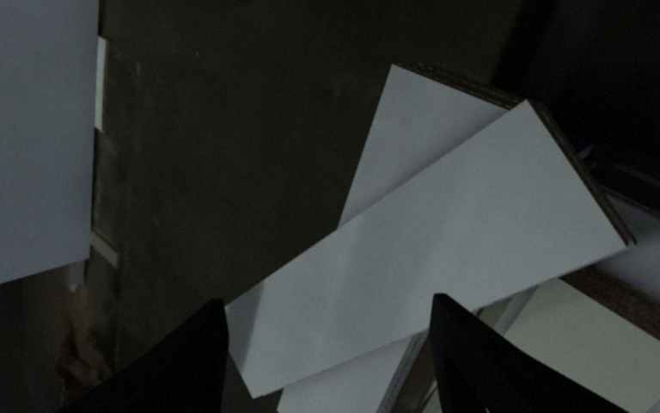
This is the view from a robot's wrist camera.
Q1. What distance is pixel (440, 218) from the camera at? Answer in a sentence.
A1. It's about 16.2 inches away.

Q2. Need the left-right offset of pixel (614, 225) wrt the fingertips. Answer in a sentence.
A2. I'd say 8.4 inches right.

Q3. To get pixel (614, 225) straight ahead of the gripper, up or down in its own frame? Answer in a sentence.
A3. Move the gripper down.

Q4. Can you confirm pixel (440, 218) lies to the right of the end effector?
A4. Yes.

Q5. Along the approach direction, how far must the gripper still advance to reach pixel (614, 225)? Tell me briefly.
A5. Roughly 7.6 inches ahead of the tips.

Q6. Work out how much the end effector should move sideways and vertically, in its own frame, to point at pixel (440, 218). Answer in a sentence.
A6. The gripper should go 4.1 inches right and 5.1 inches down.

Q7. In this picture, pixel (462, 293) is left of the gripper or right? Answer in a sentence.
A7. It's right for pixel (462, 293).

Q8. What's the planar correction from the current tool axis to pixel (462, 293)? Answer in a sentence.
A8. Shift 4.9 inches right and 7.5 inches down.

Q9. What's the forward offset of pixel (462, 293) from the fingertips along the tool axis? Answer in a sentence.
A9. I'd say 9.2 inches.

